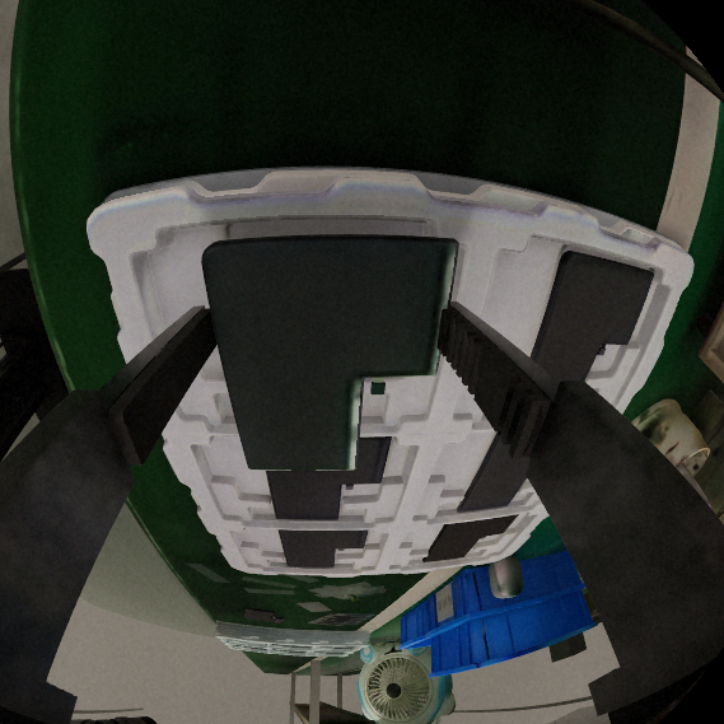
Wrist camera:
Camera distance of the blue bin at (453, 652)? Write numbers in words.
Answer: Two hundred ninety-one millimetres
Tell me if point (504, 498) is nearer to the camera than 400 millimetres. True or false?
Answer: True
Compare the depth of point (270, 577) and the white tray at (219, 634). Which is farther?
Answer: The white tray at (219, 634)
